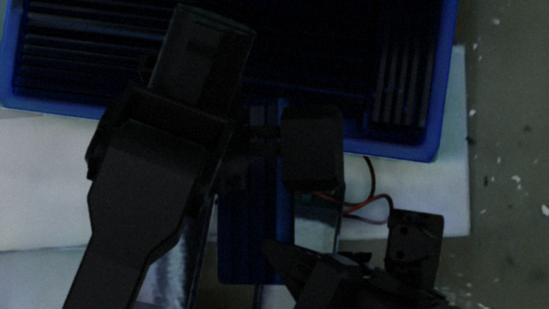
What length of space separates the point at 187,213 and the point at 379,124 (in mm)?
361

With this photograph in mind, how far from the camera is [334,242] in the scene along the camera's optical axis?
1.373 meters

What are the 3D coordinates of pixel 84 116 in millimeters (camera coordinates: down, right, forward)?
(-32, -160, 1340)

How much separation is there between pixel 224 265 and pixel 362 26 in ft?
0.787

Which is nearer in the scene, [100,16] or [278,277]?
[278,277]

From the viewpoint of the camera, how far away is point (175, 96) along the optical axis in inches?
40.99

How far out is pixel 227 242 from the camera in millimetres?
1258

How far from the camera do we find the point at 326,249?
4.498 feet

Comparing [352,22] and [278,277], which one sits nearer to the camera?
[278,277]

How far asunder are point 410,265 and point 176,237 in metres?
0.239

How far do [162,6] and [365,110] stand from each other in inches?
7.65

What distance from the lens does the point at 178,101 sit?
1.042 metres

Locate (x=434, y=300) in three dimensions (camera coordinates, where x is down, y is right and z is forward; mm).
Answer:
(110, 120, 1190)

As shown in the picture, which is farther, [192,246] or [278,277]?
[192,246]

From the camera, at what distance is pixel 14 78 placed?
4.398 ft

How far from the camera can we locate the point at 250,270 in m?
1.252

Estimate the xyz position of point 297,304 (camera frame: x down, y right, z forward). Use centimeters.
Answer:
(10.7, 1.7, 113.9)

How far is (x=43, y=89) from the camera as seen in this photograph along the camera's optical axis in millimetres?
1405

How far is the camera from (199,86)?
40.89 inches

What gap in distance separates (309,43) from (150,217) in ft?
1.270

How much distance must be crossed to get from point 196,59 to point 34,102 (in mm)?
340
